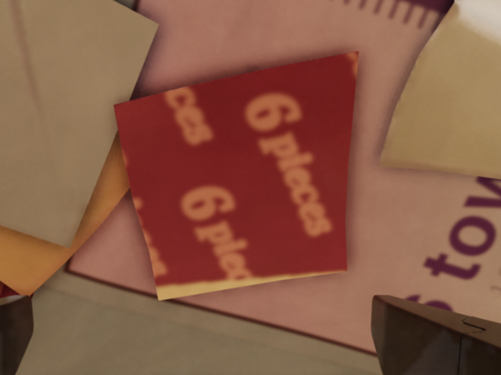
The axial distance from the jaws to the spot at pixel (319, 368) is 7.8 centimetres.
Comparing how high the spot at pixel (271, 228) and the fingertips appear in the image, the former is higher.
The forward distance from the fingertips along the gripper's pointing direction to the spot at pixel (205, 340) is 7.4 centimetres.
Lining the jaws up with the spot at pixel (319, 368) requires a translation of 4.1 centimetres right and 6.8 centimetres down.
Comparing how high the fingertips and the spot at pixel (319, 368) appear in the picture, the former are higher.
